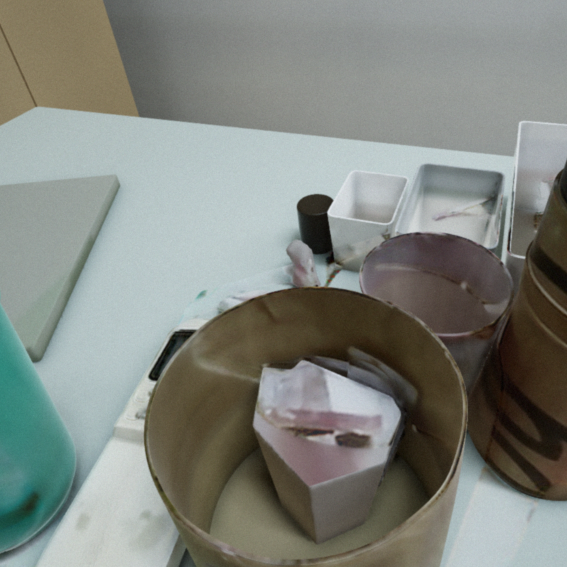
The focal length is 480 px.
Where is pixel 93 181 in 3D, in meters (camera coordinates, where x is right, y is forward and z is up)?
(-0.186, 0.483, 0.102)

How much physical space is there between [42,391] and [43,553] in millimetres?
71

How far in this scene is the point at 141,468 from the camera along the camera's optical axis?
0.837ft

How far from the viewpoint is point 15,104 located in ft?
4.488

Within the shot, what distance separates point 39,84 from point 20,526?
1.493 metres

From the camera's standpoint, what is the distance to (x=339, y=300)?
211 millimetres

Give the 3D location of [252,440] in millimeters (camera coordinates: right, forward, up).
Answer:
(-15, 263, -82)

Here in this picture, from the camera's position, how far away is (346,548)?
228 mm

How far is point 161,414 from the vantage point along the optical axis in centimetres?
18.6

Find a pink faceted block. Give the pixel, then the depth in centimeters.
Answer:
[357, 430], 21.5 centimeters

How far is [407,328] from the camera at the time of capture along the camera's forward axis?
197mm

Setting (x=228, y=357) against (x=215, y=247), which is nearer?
(x=228, y=357)

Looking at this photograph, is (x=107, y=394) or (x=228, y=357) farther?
(x=107, y=394)

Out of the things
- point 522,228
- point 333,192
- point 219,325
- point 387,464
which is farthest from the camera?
point 333,192

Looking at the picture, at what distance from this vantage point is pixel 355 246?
0.345 m

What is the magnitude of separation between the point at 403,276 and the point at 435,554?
14.8 centimetres

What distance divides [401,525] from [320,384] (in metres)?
0.098

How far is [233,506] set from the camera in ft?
0.816
